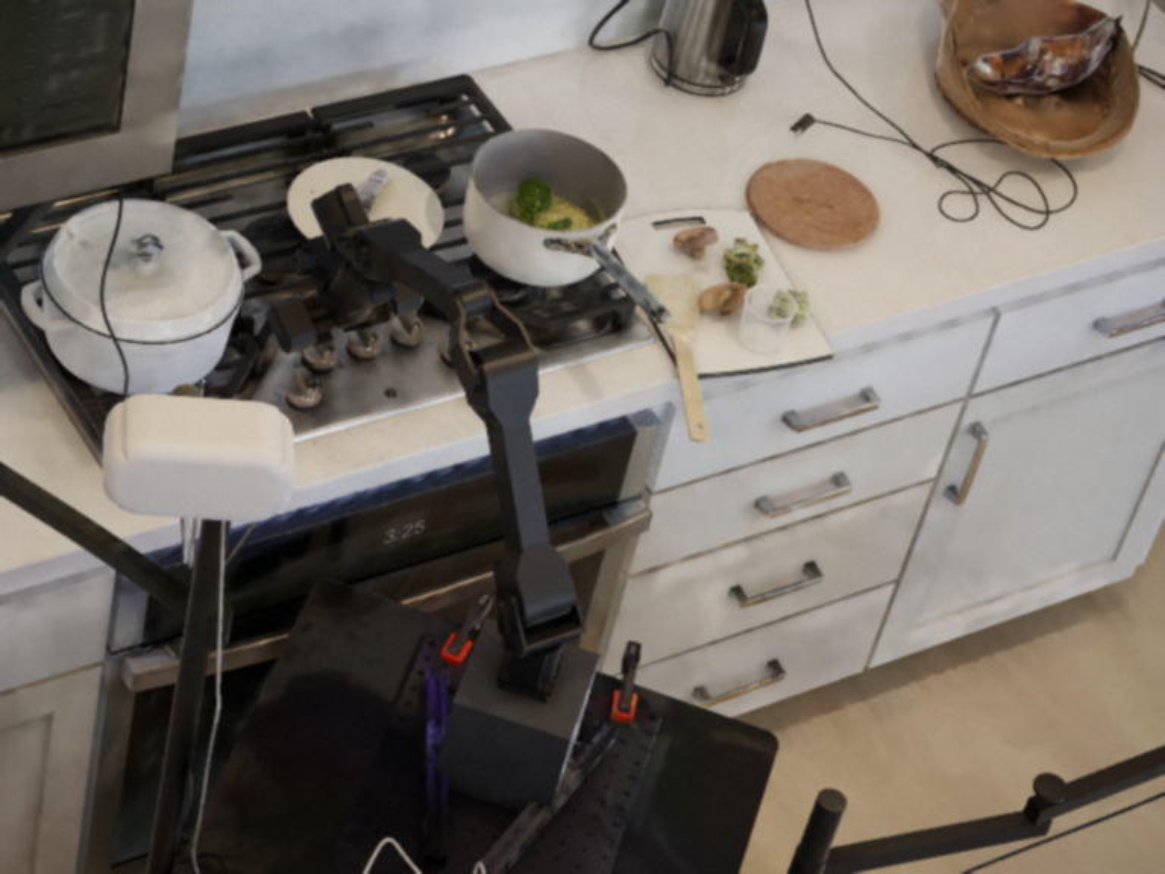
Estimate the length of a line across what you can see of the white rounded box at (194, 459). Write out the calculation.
True size ≈ 17.7 cm
Edge pixels: (119, 508), (277, 408)
Size in the image = sqrt((277 - 119)^2 + (508 - 408)^2) = 187 px
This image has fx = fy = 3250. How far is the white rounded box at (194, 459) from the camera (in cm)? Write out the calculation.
Depth = focal length * true size / size in the image = 3250 * 17.7 / 187 = 307.6 cm
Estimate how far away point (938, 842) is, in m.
3.17
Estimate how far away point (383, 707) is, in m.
3.85
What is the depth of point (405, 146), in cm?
437.3
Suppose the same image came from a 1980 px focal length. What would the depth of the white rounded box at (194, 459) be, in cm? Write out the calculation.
Depth = focal length * true size / size in the image = 1980 * 17.7 / 187 = 187.4 cm
